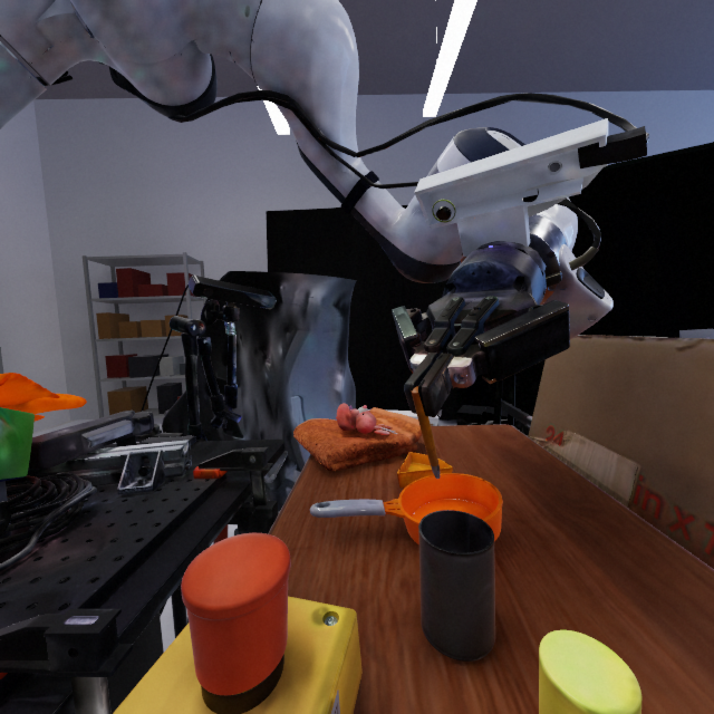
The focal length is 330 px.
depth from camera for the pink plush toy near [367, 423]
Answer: 19.3 in.
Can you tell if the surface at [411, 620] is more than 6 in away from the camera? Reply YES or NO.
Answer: YES.
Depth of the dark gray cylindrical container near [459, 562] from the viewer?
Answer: 6.8 in.
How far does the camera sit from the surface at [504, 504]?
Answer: 13.1 in.
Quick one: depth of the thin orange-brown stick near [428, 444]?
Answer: 7.9 in.
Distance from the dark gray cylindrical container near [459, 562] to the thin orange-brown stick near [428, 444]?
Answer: 2.5 in.
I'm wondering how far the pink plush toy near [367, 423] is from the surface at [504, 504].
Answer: 8.4 in.
